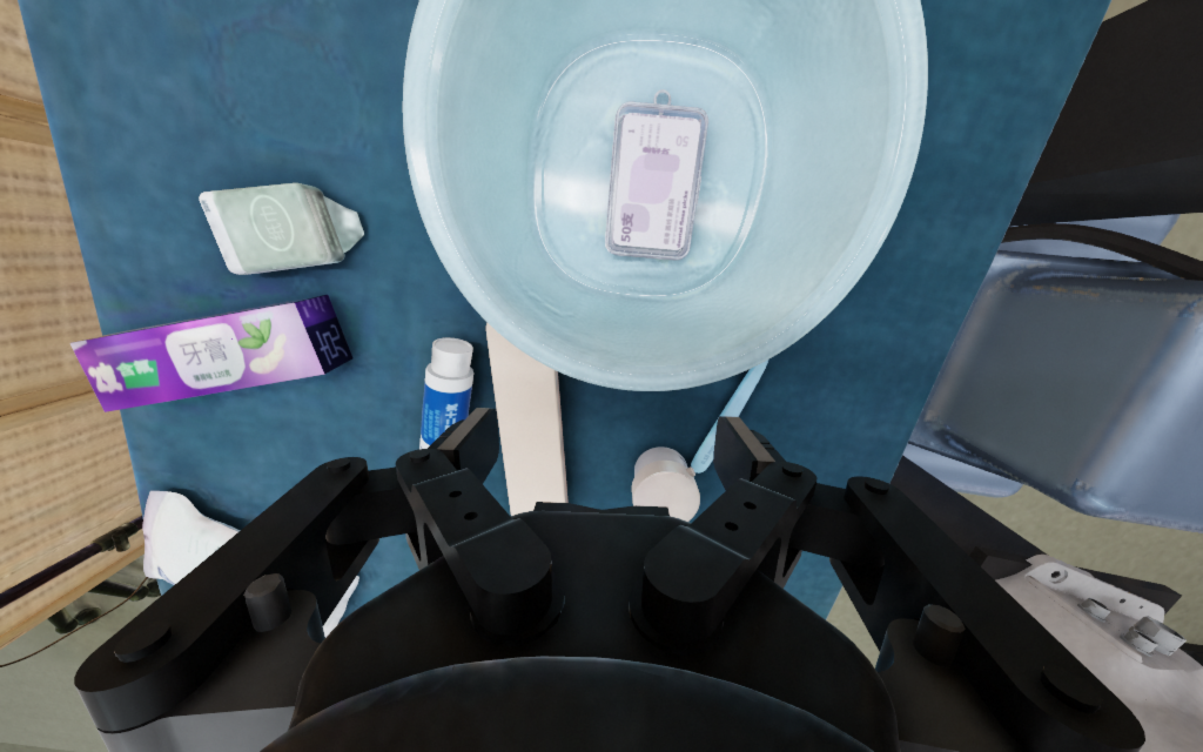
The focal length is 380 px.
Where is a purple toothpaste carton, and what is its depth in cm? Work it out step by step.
Pixel: (114, 361)
Opposite edges: (205, 316), (219, 392)
Size in pixels = sqrt((219 - 205)^2 + (392 - 316)^2) = 77 px
Actual size ≈ 5.9 cm
Depth = focal length * actual size / size in pixels = 380 * 5.9 / 77 = 29.1 cm
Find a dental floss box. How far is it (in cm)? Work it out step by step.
Pixel: (669, 158)
Opposite edges: (610, 169), (701, 178)
Size in pixels = sqrt((701 - 610)^2 + (178 - 169)^2) = 91 px
Actual size ≈ 5.9 cm
Depth = focal length * actual size / size in pixels = 380 * 5.9 / 91 = 24.6 cm
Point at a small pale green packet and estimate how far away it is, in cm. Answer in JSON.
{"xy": [276, 239], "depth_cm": 27.0}
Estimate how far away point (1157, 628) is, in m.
0.32
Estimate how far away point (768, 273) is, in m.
0.26
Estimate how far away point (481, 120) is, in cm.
22.3
